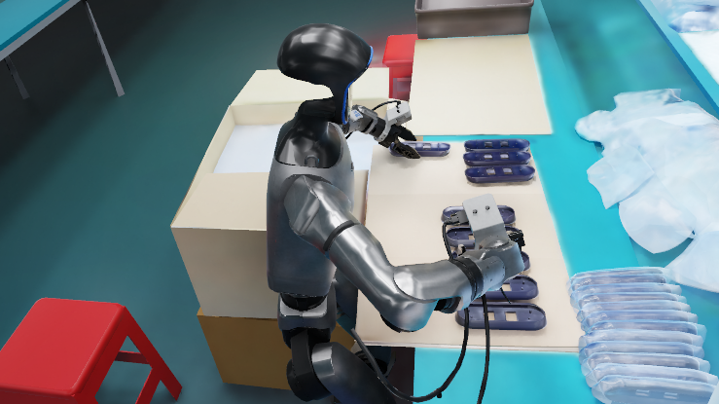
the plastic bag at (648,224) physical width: 0.4 ft
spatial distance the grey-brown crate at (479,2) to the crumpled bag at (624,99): 2.8 ft
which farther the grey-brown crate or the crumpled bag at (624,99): The grey-brown crate
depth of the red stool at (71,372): 4.7 ft
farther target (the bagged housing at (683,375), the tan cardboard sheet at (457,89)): The tan cardboard sheet
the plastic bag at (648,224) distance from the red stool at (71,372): 4.5 ft
